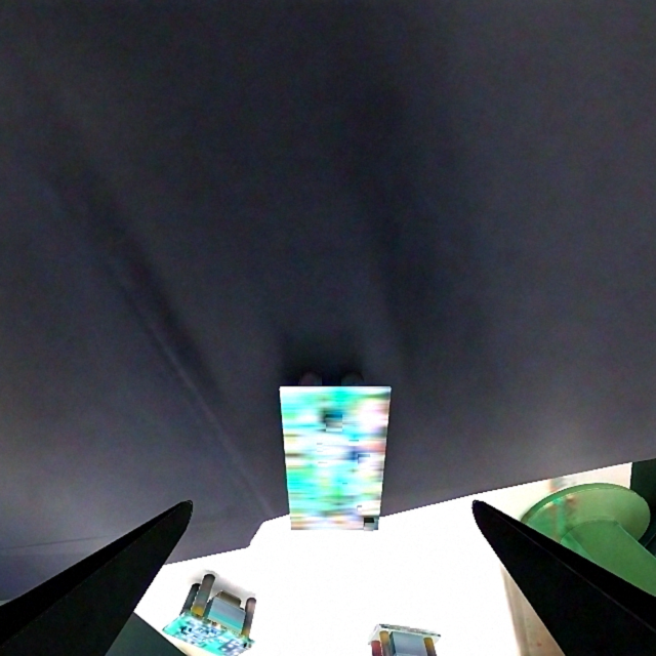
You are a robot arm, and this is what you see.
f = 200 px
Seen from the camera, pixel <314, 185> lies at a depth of 6.5 cm.
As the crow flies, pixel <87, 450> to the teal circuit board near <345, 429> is 13.0 cm.
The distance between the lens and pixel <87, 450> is 9.8 cm.
